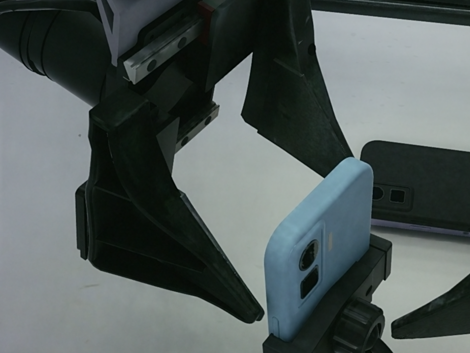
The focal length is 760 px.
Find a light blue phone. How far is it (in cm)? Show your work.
Pixel: (295, 276)
Edges: (266, 305), (373, 176)
Size in the image = √((373 - 266)² + (305 - 176)²) = 168 px
Real size ≈ 8.0 cm
Depth = focal length · real size / size in the image = 760 · 8.0 / 168 = 36.2 cm
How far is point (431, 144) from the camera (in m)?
0.69
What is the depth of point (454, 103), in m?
0.72
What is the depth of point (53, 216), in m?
0.65
